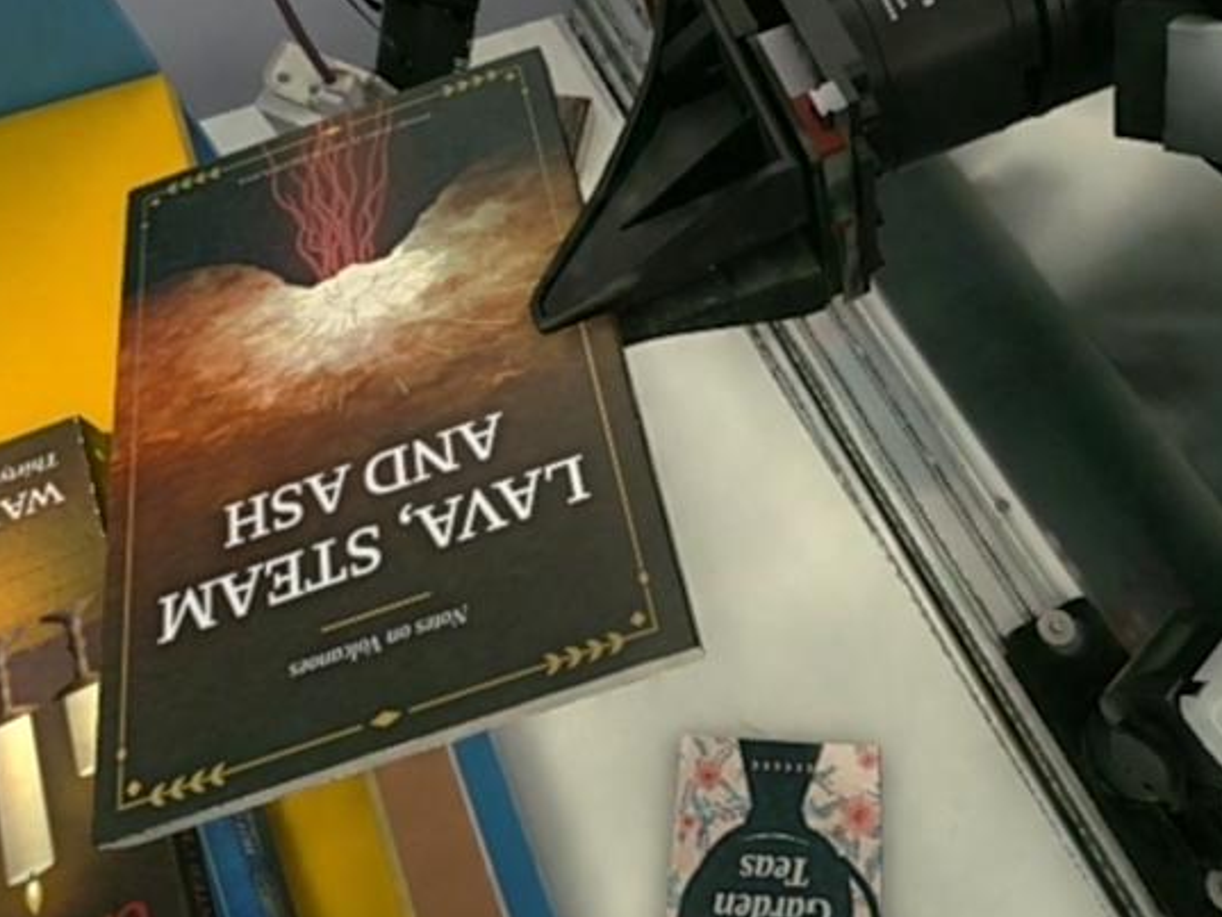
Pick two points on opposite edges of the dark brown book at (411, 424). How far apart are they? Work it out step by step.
Physical size ≈ 14.7 cm
Endpoints: (109, 505), (627, 367)
Apparent size = √((627 − 109)² + (505 − 367)²) = 536 px
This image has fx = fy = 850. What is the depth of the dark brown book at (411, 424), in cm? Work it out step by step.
Distance = focal length × physical size ÷ apparent size = 850 × 14.7 ÷ 536 = 23.3 cm
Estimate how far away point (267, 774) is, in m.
0.192
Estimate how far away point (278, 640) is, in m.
0.205
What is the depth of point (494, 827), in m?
0.528
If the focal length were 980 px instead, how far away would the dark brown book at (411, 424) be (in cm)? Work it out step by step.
Distance = focal length × physical size ÷ apparent size = 980 × 14.7 ÷ 536 = 26.9 cm
